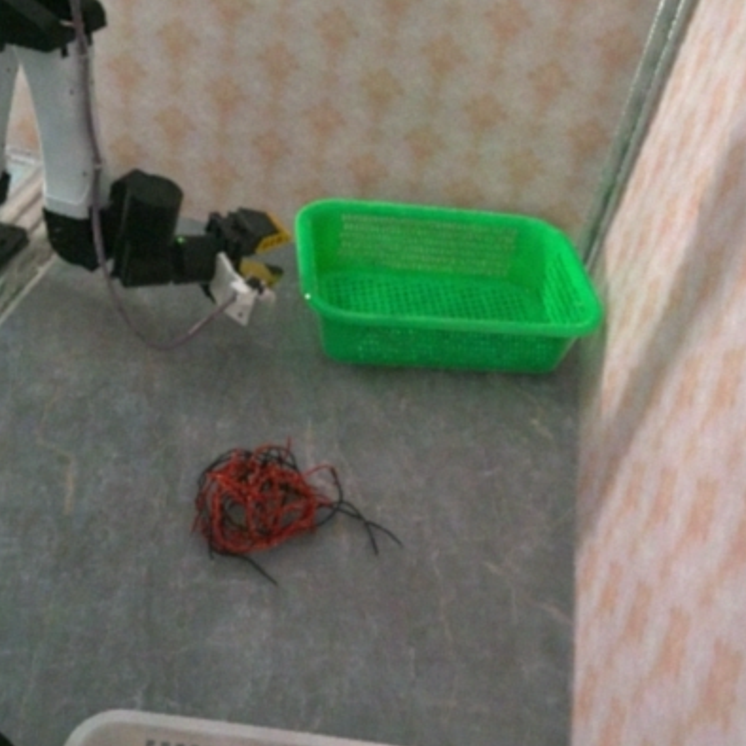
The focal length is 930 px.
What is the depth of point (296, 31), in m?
1.22
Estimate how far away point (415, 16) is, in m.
1.18
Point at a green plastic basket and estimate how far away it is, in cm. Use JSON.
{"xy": [370, 294], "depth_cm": 126.2}
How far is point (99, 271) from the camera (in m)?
1.20
